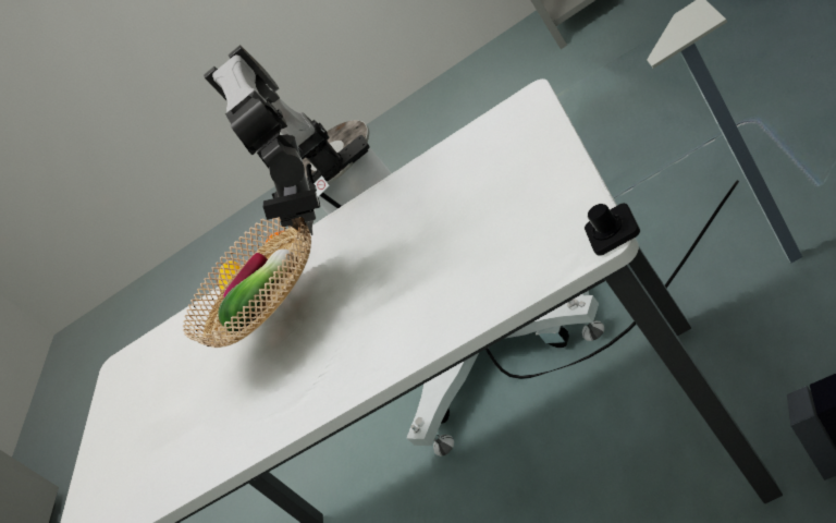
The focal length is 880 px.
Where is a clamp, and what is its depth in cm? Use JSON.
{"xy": [619, 222], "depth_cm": 130.2}
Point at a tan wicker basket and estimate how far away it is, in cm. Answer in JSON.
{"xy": [279, 241], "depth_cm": 172.7}
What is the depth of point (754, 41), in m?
2.706
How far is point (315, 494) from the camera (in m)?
2.507
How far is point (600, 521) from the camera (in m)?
1.911
